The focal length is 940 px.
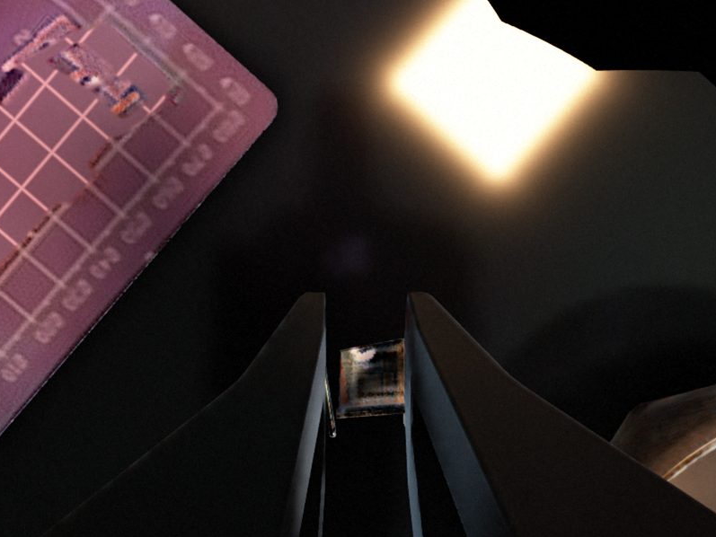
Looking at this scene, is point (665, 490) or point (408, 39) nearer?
point (665, 490)

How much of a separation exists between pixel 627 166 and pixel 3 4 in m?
0.134

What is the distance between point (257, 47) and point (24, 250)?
0.214 feet

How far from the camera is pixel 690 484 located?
189mm

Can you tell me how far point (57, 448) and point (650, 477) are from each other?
16.1 centimetres

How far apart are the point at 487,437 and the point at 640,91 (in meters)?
0.138

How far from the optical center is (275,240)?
7.92 inches

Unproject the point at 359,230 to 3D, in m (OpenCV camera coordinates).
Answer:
(0.000, -0.008, 0.201)

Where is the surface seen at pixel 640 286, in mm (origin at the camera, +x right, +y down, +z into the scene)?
(61, 4, 205)

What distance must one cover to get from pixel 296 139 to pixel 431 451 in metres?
0.098

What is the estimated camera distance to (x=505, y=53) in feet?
0.646

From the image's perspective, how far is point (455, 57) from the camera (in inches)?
7.75

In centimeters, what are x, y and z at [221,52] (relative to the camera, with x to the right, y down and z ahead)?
(-2.8, -4.5, 19.2)

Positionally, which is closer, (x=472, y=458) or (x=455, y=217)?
(x=472, y=458)

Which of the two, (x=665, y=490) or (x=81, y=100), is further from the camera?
(x=81, y=100)

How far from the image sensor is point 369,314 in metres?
0.204

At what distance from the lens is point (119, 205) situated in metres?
0.196

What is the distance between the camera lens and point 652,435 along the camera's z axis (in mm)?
166

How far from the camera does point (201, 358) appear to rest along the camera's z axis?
0.204m

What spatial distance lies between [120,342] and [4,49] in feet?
0.216

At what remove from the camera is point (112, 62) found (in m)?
0.192
